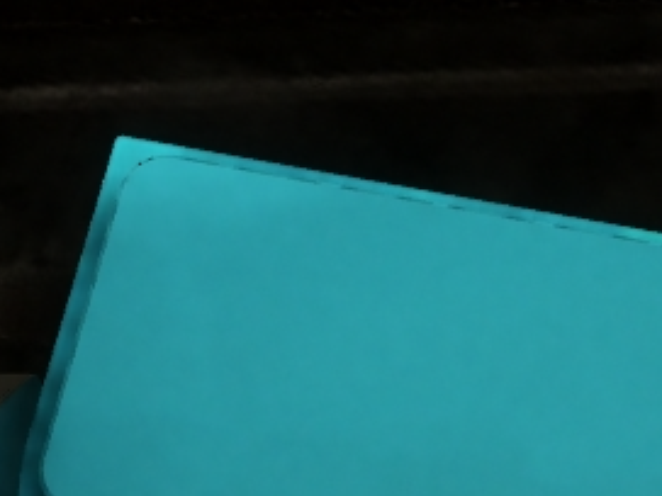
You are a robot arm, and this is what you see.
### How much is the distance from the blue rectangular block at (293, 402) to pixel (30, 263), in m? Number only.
0.049

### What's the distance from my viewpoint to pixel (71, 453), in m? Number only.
0.128

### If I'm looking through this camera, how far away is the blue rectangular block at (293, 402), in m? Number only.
0.128

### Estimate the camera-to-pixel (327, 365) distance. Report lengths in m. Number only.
0.129

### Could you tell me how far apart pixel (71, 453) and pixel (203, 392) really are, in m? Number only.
0.010

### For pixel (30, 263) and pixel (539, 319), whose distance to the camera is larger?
pixel (30, 263)

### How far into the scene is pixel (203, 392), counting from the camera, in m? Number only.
0.129

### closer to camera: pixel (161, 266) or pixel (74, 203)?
pixel (161, 266)

